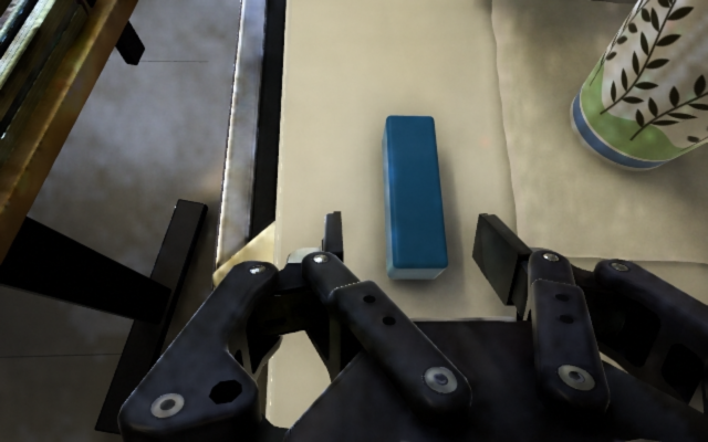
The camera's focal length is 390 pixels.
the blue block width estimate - 0.027 m
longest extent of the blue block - 0.078 m
